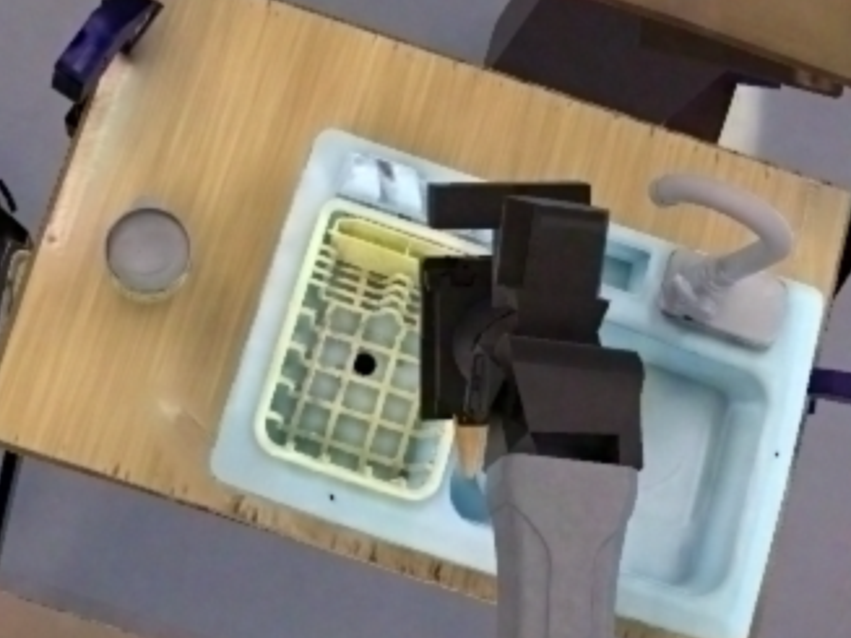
the can near (147,274) physical width: 6.8 cm
the can near (147,274)–the yellow dish rack near (381,259) distance: 16.8 cm
depth of the can near (147,274): 112.3 cm
